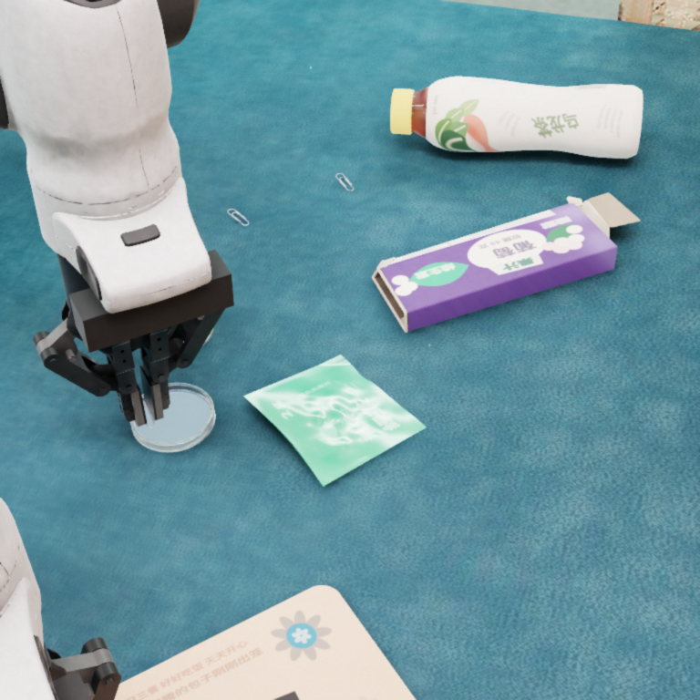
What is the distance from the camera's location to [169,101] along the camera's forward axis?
2.258ft

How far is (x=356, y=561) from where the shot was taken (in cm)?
79.3

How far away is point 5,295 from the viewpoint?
0.989m

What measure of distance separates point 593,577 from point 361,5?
73.8 cm

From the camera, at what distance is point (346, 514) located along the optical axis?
0.820 metres

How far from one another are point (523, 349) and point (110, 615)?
359 mm

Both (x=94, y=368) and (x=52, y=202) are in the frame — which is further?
(x=94, y=368)

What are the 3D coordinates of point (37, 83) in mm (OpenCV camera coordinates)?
(-162, -138, 642)

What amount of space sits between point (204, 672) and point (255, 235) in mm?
412

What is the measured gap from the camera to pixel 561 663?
736mm

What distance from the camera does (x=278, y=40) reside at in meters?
1.252

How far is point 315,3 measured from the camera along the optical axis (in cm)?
130.4

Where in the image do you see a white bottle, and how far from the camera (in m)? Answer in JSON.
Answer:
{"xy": [477, 128], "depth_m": 1.060}

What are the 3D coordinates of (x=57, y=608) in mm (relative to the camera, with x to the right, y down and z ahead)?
(-183, 162, 776)

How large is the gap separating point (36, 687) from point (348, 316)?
1.647ft

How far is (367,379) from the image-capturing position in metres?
0.908

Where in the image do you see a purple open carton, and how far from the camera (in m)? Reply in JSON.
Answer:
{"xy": [435, 286], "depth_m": 0.944}

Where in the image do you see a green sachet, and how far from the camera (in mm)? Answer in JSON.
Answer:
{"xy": [330, 423], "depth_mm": 871}

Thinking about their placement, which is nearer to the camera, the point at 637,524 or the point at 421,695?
the point at 421,695
